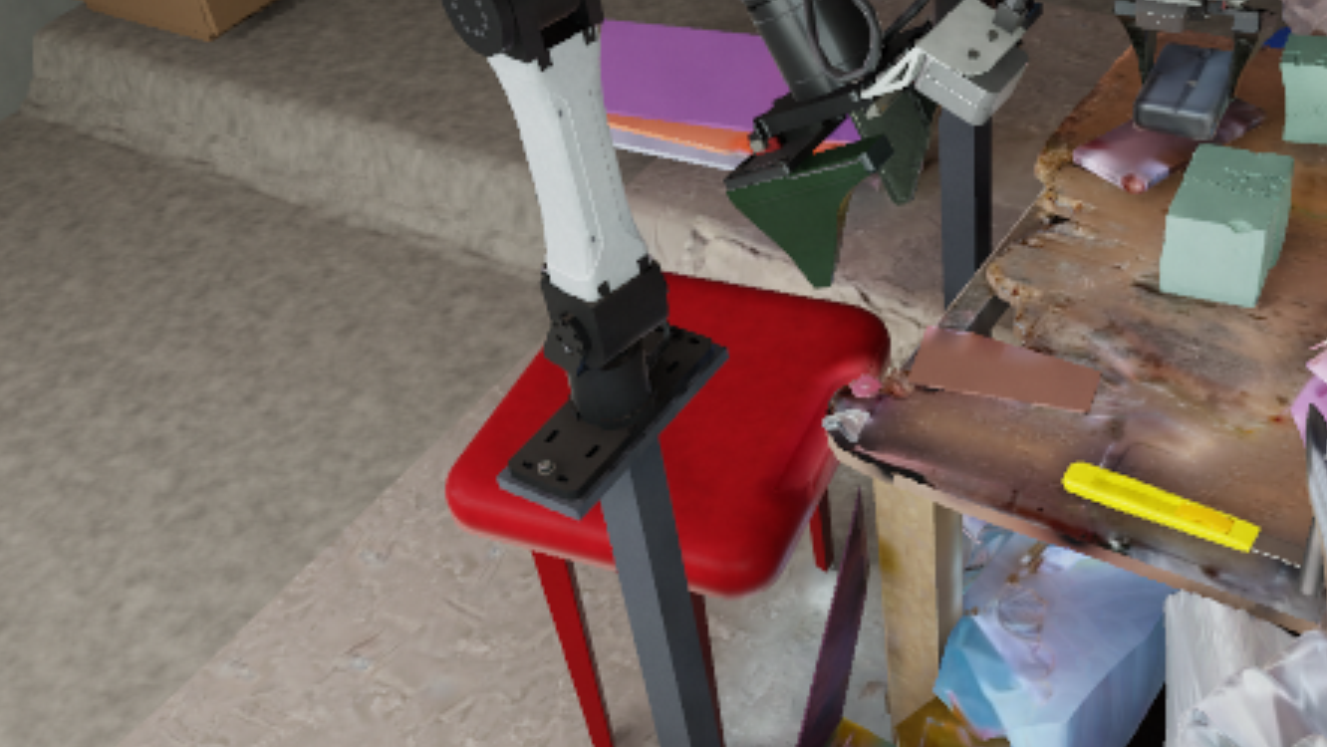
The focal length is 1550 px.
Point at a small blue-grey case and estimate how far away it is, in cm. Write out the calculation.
Pixel: (1196, 73)
Edges: (1143, 83), (1228, 97)
Span in the image = √((1228 - 1143)² + (97 - 83)²) = 86 px
True span ≈ 7.5 cm
Distance from the camera = focal length · true span / span in the image = 1550 · 7.5 / 86 = 135.2 cm
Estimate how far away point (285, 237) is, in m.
2.780
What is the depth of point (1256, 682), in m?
0.920
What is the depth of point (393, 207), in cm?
276.8
